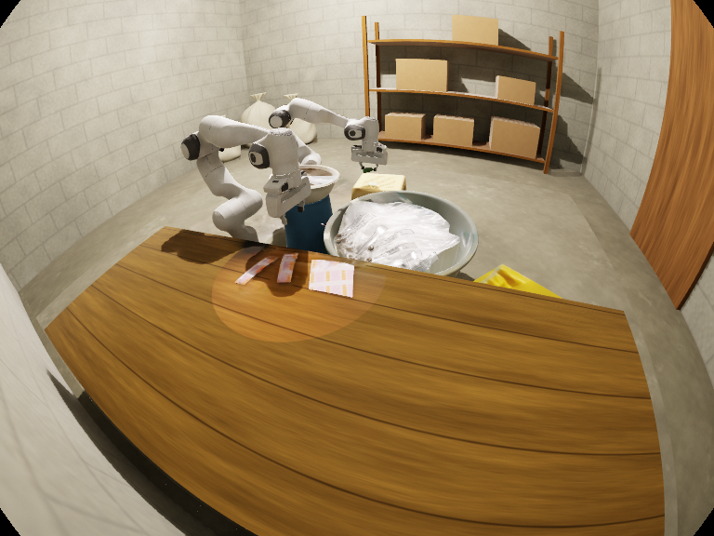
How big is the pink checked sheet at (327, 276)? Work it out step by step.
Physical size ≈ 12.2 cm
Edge pixels: (309, 274), (353, 280)
Size in pixels = √((353 - 309)² + (280 - 274)²) = 44 px
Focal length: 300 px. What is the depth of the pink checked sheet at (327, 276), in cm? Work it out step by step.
Distance from the camera = focal length × physical size / size in pixels = 300 × 12.2 / 44 = 83.2 cm
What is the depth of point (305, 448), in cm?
42.9
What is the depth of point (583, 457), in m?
0.345
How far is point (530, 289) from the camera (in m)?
0.873
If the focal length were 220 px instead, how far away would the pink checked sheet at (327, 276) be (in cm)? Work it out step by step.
Distance from the camera = focal length × physical size / size in pixels = 220 × 12.2 / 44 = 61.0 cm
